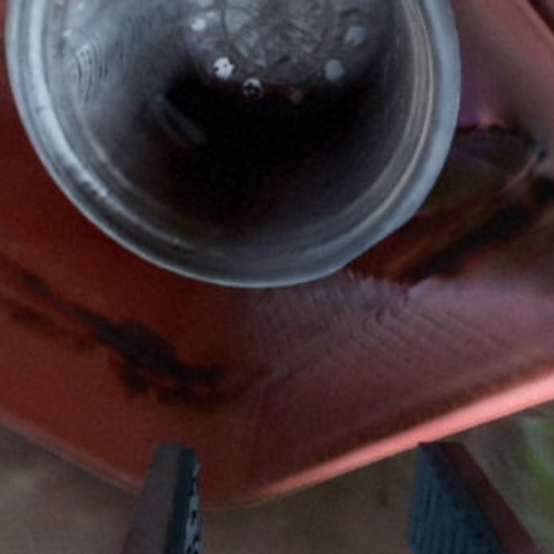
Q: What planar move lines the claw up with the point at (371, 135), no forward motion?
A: right: 42 mm, up: 65 mm
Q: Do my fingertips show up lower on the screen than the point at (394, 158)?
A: yes
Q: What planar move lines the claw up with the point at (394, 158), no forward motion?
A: right: 43 mm, up: 58 mm
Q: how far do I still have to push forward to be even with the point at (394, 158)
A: approximately 117 mm
